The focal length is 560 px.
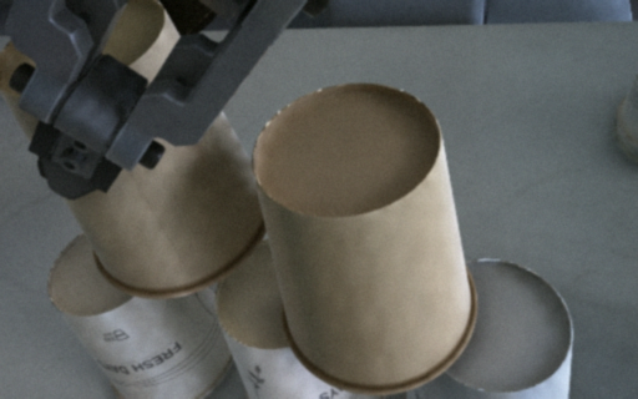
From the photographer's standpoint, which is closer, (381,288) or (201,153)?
(381,288)

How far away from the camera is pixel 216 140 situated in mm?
181

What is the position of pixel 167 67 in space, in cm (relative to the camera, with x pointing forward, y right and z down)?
(10.9, -2.9, -2.5)

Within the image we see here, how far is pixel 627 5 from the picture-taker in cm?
74.2

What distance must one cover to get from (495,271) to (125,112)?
6.22 inches

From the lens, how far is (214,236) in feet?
0.627

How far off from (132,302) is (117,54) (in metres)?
0.115

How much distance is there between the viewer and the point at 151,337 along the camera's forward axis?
250 millimetres

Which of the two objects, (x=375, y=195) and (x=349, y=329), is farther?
(x=349, y=329)

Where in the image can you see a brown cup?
(390, 233)

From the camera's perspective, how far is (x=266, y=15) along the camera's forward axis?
8.6 centimetres

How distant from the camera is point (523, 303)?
20.5 cm

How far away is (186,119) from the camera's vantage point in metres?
0.100

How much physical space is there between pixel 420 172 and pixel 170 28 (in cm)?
8.2

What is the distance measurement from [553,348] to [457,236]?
5.9cm

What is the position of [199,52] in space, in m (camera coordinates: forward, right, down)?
(0.106, -0.022, -0.028)

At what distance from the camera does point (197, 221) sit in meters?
0.184

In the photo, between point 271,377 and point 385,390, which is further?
point 271,377
